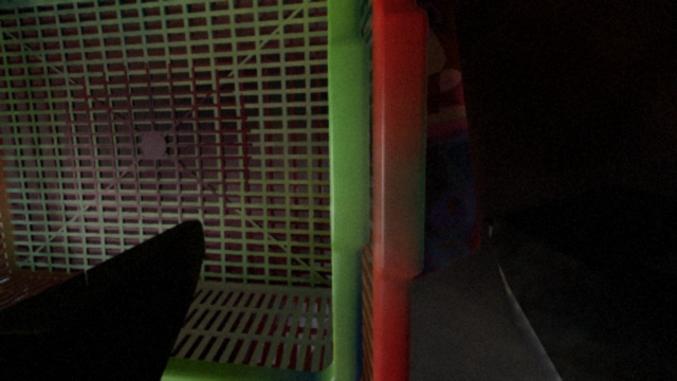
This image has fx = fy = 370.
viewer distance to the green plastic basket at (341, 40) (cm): 13.7
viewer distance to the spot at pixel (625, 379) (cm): 7.0
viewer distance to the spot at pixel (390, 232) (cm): 12.7
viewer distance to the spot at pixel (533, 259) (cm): 9.3
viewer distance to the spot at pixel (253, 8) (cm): 22.1
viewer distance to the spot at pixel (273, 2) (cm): 22.1
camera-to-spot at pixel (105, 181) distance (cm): 26.0
